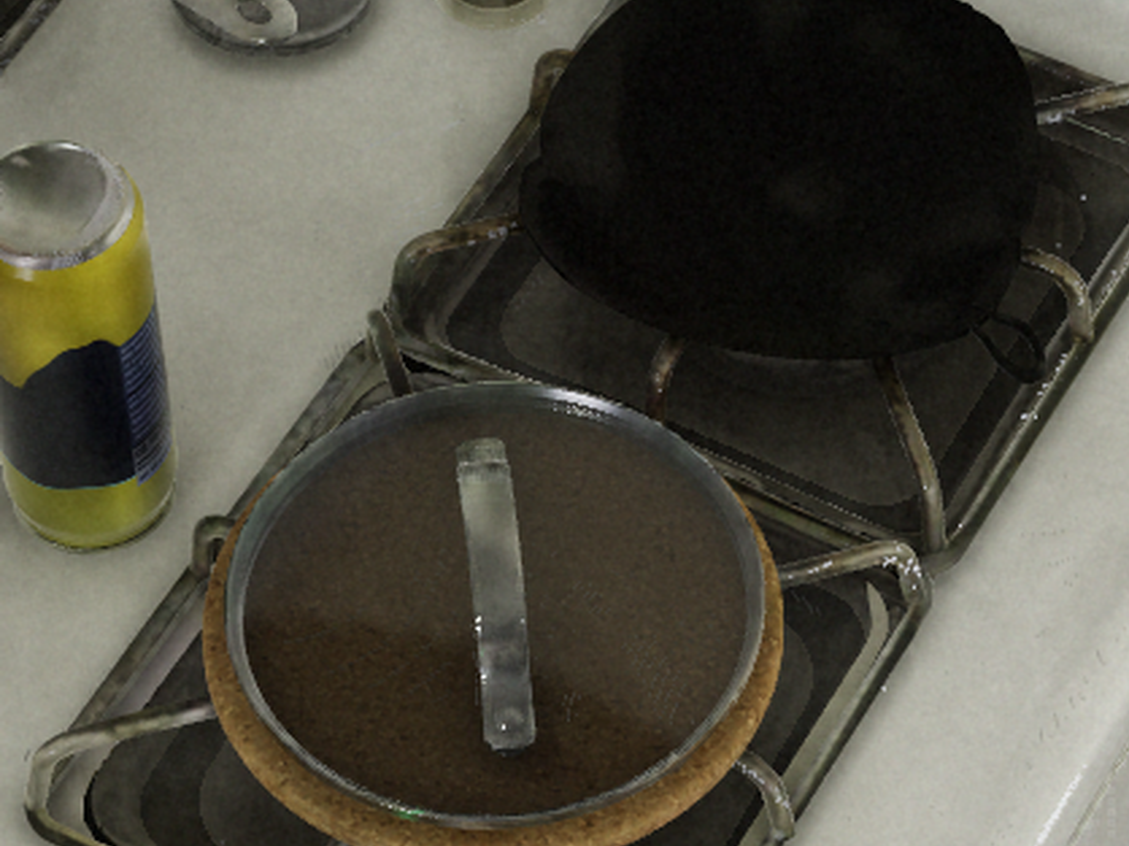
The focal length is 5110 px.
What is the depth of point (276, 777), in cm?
155.7
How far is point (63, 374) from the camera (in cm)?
158.7
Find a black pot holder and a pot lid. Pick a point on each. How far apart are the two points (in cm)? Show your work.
Black pot holder: at (700, 187), depth ≈ 171.4 cm
Pot lid: at (428, 677), depth ≈ 156.8 cm
Difference across the image ≈ 17.3 cm
Depth difference = 171.4 - 156.8 = 14.6 cm
Distance = √(difference across the image² + depth difference²) = √(17.3² + 14.6²) = 22.6 cm
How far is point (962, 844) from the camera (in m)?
1.599
